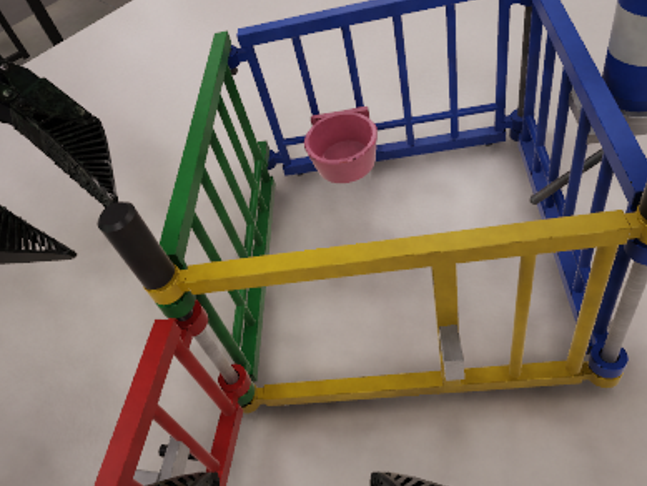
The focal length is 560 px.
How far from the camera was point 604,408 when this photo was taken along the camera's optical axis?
25.2cm

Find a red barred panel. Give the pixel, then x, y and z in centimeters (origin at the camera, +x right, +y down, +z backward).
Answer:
(143,385), at (-6.1, 4.8, -18.7)

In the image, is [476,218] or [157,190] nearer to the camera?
[476,218]

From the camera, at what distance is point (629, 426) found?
0.245 metres

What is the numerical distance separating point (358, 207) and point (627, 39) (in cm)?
17.9

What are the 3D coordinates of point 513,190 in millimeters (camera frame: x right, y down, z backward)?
(114, -32, -341)

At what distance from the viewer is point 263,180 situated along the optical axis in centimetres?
37.0

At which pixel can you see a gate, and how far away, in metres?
(331, 260), 0.189 metres

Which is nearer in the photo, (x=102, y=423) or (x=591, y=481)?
(x=591, y=481)

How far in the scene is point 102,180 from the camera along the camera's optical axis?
0.284 m

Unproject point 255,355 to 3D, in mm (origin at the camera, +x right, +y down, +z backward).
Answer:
(-36, 58, -290)

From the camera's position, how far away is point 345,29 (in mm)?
302

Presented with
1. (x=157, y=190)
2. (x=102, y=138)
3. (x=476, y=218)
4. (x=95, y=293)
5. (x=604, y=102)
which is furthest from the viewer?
(x=157, y=190)

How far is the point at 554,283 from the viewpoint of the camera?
0.969 ft

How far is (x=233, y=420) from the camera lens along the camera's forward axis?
255mm

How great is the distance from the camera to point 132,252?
0.179m

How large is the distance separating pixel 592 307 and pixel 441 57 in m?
0.287

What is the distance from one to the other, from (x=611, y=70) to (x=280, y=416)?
213 millimetres

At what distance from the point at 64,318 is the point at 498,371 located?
260 mm
